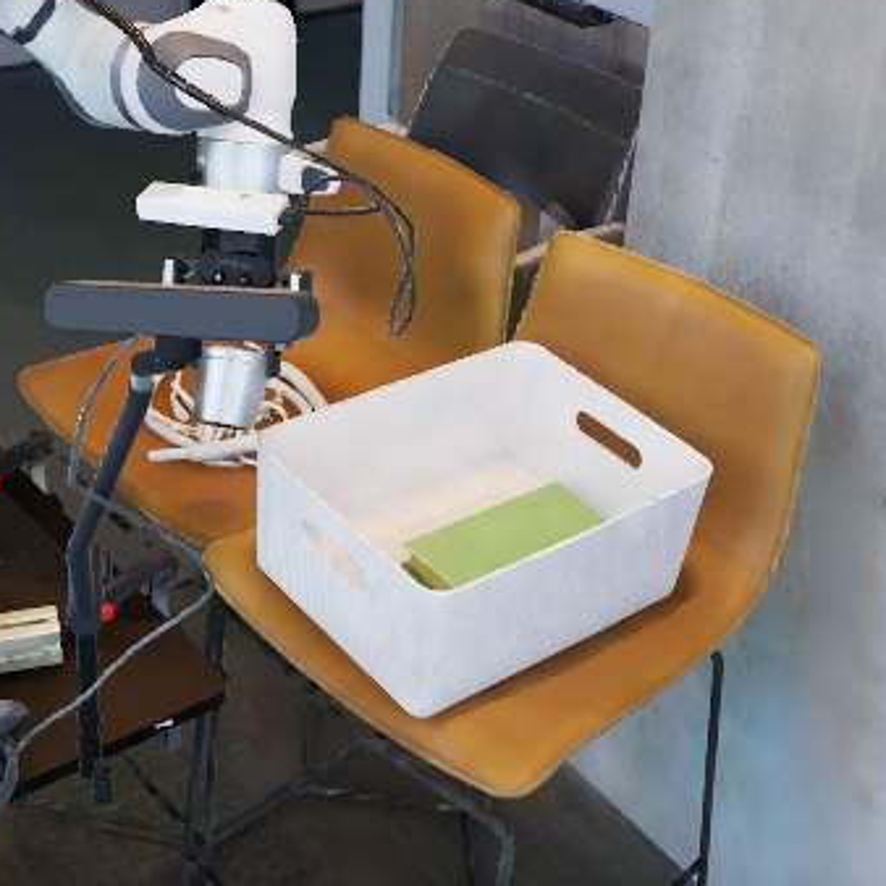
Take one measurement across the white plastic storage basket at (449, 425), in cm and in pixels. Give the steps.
Physical span ≈ 42.4 cm
Edges: (291, 600), (652, 419)
Span in the image = √((652 − 291)² + (600 − 419)²) = 404 px
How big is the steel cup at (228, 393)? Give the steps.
Physical span ≈ 7.3 cm
Edges: (223, 426), (236, 349)
Span in the image = √((236 − 223)² + (426 − 349)²) = 78 px
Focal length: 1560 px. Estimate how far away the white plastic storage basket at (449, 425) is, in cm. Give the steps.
Depth = focal length × physical span / span in the image = 1560 × 42.4 / 404 = 163.7 cm
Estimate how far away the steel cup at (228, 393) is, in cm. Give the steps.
Depth = focal length × physical span / span in the image = 1560 × 7.3 / 78 = 146.0 cm
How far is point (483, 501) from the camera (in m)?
1.740
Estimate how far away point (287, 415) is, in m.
1.856
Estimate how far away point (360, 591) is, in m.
1.448
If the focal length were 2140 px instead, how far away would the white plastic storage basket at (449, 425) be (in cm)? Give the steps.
Depth = focal length × physical span / span in the image = 2140 × 42.4 / 404 = 224.6 cm
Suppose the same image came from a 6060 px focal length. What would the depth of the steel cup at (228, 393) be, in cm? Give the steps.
Depth = focal length × physical span / span in the image = 6060 × 7.3 / 78 = 567.2 cm
